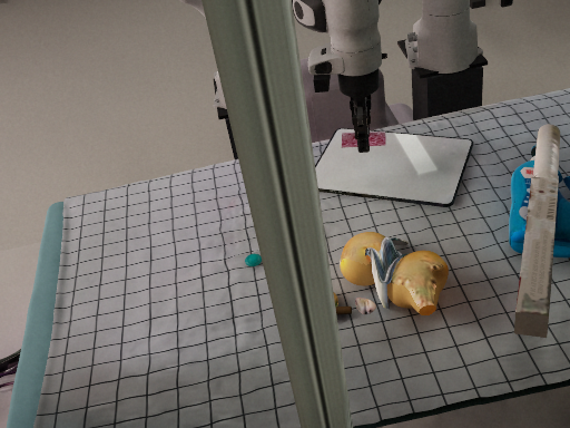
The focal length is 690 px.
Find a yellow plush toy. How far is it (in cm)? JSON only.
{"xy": [420, 288], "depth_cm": 103.4}
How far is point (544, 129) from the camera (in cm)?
126.8
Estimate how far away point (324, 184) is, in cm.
138.8
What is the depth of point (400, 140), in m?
1.468
